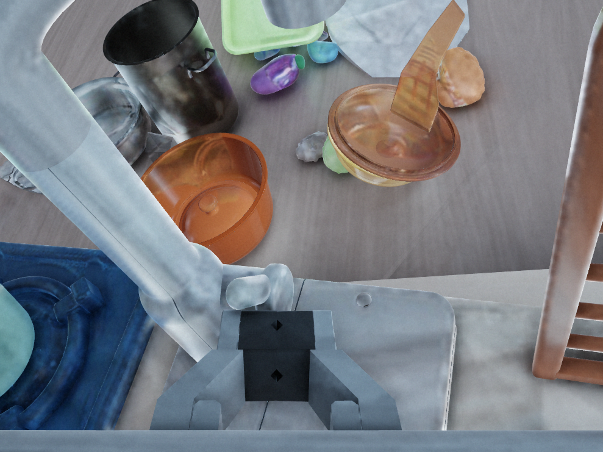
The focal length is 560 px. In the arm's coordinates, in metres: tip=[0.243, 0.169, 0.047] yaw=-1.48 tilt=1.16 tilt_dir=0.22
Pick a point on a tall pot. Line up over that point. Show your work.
Tall pot: at (202, 96)
Spot straight below the gripper: (305, 365)
Error right in the image ≈ -0.090 m
Error up in the image ≈ 0.238 m
Image right, in the arm's axes = (cos(yaw), sin(yaw)) = (cos(-1.48), sin(-1.48)) = (0.091, -0.996)
Image up, in the arm's axes = (-sin(yaw), cos(yaw)) = (0.996, 0.091)
Move = error right × image right + error up × image up = -0.090 × (0.091, -0.996) + 0.238 × (0.996, 0.091) = (0.229, 0.111) m
New position = tip + move = (0.243, 0.169) + (0.229, 0.111) = (0.472, 0.280) m
Length of the move = √(0.229² + 0.111²) = 0.254 m
Lined up already (within 0.02 m)? 0.254 ≥ 0.02, so no
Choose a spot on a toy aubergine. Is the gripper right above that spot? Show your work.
Toy aubergine: at (284, 74)
Spot straight below the gripper: (305, 365)
Error right in the image ≈ -0.037 m
Error up in the image ≈ 0.277 m
Image right, in the arm's axes = (cos(yaw), sin(yaw)) = (cos(-1.48), sin(-1.48)) = (0.091, -0.996)
Image up, in the arm's axes = (-sin(yaw), cos(yaw)) = (0.996, 0.091)
Move = error right × image right + error up × image up = -0.037 × (0.091, -0.996) + 0.277 × (0.996, 0.091) = (0.273, 0.062) m
New position = tip + move = (0.243, 0.169) + (0.273, 0.062) = (0.516, 0.231) m
Length of the move = √(0.273² + 0.062²) = 0.280 m
Lined up (within 0.02 m)? 0.280 ≥ 0.02, so no
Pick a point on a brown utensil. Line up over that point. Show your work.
Brown utensil: at (412, 92)
Spot straight below the gripper: (305, 365)
Error right in the image ≈ 0.053 m
Error up in the image ≈ 0.196 m
Image right, in the arm's axes = (cos(yaw), sin(yaw)) = (cos(-1.48), sin(-1.48)) = (0.091, -0.996)
Image up, in the arm's axes = (-sin(yaw), cos(yaw)) = (0.996, 0.091)
Move = error right × image right + error up × image up = 0.053 × (0.091, -0.996) + 0.196 × (0.996, 0.091) = (0.200, -0.035) m
New position = tip + move = (0.243, 0.169) + (0.200, -0.035) = (0.443, 0.134) m
Length of the move = √(0.200² + (-0.035)²) = 0.203 m
Lined up already (within 0.02 m)? 0.203 ≥ 0.02, so no
